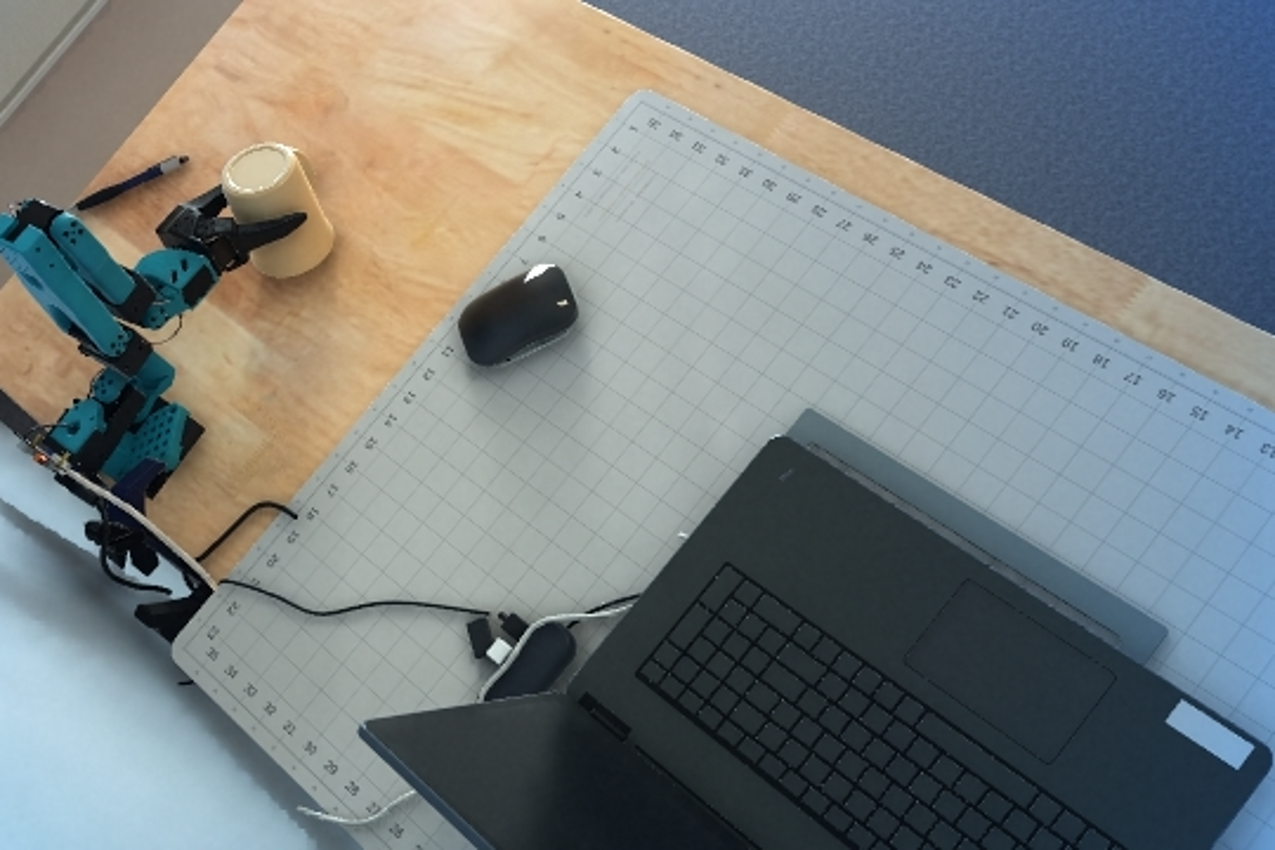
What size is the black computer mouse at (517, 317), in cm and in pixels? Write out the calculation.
Actual span ≈ 10.4 cm
Opposite edges: (463, 345), (573, 289)
Span in pixels = √((573 − 463)² + (345 − 289)²) = 123 px
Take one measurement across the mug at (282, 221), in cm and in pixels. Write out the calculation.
Actual span ≈ 11.6 cm
Opposite edges: (257, 146), (299, 273)
Span in pixels = √((299 − 257)² + (273 − 146)²) = 134 px
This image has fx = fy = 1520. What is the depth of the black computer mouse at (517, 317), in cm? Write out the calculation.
Distance from the camera = focal length × actual span / span in pixels = 1520 × 10.4 / 123 = 128.5 cm
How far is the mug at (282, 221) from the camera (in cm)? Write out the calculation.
Distance from the camera = focal length × actual span / span in pixels = 1520 × 11.6 / 134 = 131.6 cm
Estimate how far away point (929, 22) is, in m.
2.15
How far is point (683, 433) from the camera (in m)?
1.18
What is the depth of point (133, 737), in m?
1.02
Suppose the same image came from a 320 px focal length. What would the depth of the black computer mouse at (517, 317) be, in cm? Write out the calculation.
Distance from the camera = focal length × actual span / span in pixels = 320 × 10.4 / 123 = 27.1 cm
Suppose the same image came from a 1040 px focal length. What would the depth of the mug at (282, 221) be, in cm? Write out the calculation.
Distance from the camera = focal length × actual span / span in pixels = 1040 × 11.6 / 134 = 90.0 cm
